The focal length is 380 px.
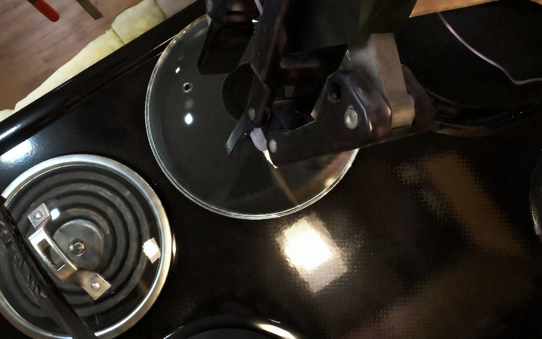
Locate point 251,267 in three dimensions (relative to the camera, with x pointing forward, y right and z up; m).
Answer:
(0.368, -0.019, -0.096)

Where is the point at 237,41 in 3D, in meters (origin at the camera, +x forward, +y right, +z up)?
(0.191, -0.017, 0.065)

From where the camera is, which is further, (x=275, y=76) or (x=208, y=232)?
(x=208, y=232)

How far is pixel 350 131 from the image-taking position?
0.106m

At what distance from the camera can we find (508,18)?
0.374 meters

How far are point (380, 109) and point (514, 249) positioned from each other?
354 mm

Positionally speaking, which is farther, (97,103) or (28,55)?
(28,55)

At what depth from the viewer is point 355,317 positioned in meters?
0.364

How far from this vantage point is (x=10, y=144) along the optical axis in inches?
14.86

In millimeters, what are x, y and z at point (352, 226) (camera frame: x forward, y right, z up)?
(372, 81, -56)

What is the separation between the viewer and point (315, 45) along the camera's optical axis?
11.8 cm

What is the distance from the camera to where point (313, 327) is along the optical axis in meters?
0.363

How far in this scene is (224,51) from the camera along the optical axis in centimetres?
19.5

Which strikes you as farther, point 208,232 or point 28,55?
point 28,55

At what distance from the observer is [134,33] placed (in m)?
0.451

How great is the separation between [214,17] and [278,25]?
64mm

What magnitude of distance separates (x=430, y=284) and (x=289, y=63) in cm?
31.2

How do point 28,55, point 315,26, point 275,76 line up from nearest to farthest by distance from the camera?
point 315,26 < point 275,76 < point 28,55

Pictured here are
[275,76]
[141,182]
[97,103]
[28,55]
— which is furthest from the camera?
[28,55]

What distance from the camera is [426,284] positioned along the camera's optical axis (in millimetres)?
367

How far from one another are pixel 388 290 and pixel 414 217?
0.075 meters

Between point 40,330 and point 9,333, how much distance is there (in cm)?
4.2

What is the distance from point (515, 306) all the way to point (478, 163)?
0.142 metres
